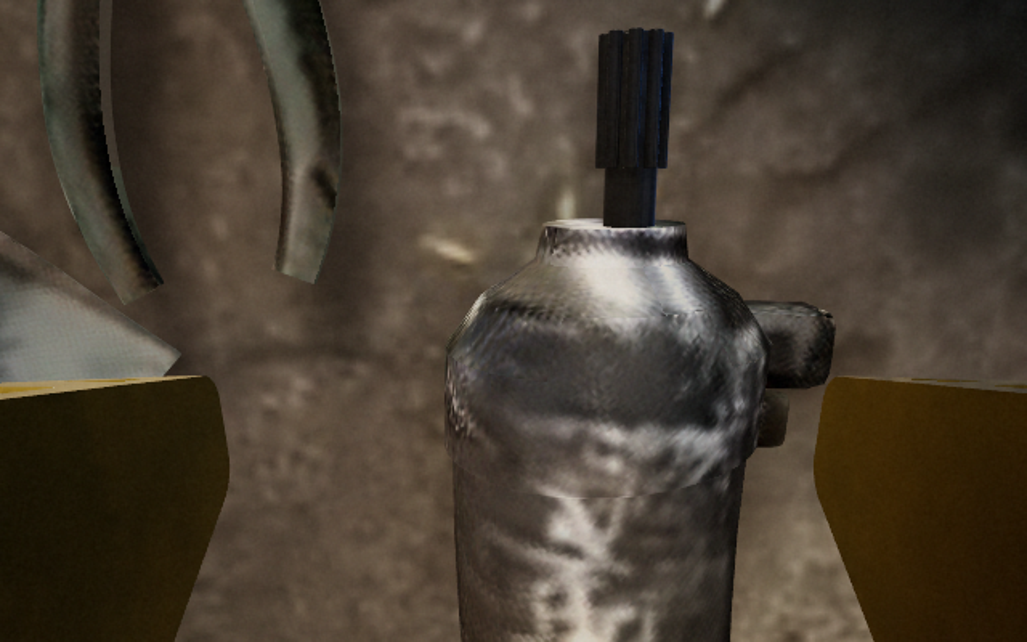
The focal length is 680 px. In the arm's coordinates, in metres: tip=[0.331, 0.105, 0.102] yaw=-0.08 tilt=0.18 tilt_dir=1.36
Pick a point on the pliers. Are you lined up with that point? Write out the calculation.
Pliers: pixel (101, 215)
Going straight down, the gripper lands at: (518, 376)
Gap right in the picture ~ -0.073 m
Gap up in the picture ~ 0.021 m
Picture right, in the arm's axes = (cos(yaw), sin(yaw)) = (cos(-0.08), sin(-0.08)) = (0.997, -0.080)
Picture up, in the arm's axes = (-sin(yaw), cos(yaw)) = (0.080, 0.997)
Move = gap right * picture right + gap up * picture up = -0.073 * (0.997, -0.080) + 0.021 * (0.080, 0.997) = (-0.071, 0.027) m
Target = tip + move = (0.331, 0.105) + (-0.071, 0.027) = (0.260, 0.132) m
Length of the move = sqrt((-0.071)**2 + 0.027**2) = 0.076 m
Lined up (within 0.02 m)? 0.076 >= 0.02, so no
